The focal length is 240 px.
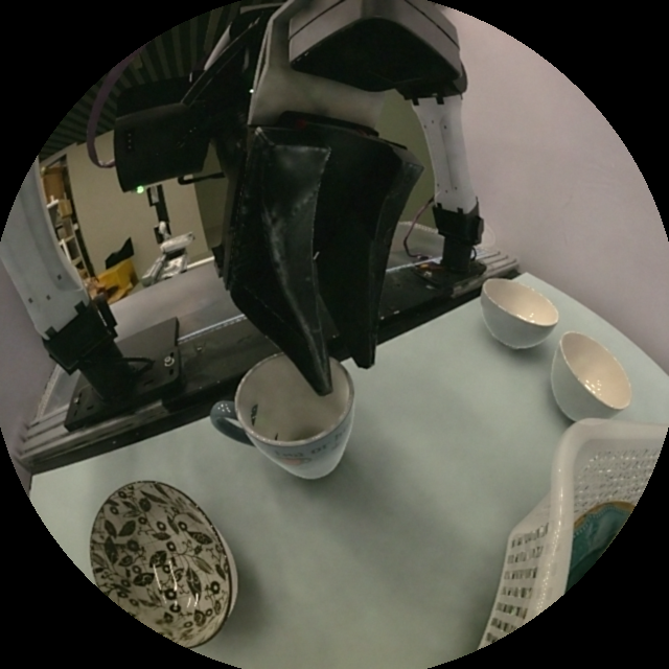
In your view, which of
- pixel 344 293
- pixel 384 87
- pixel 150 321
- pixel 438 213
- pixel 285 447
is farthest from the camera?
pixel 150 321

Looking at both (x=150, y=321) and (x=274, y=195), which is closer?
(x=274, y=195)

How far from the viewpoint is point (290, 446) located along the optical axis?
0.341ft

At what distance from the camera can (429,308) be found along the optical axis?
38.1 cm

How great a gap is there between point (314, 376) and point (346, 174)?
0.338ft

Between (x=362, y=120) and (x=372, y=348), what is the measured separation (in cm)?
11.9

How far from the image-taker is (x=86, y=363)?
0.164m

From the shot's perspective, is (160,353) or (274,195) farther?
(160,353)

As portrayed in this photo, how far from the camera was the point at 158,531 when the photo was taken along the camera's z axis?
0.102 meters

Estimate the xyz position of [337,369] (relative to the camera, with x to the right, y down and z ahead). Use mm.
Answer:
(2, 22, 148)

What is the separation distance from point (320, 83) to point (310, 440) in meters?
0.149

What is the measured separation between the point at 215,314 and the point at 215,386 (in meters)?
0.175

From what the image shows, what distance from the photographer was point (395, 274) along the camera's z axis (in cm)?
45.3

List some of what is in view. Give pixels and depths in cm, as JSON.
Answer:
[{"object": "white plastic basket", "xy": [573, 442], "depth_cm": 6.4}, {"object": "small white bowl", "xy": [575, 386], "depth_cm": 13.9}]

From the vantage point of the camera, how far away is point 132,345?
0.296m

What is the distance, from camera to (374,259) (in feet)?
0.369

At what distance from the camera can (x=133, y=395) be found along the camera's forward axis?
208 mm

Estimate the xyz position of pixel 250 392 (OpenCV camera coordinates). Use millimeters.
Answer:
(-54, 37, 144)
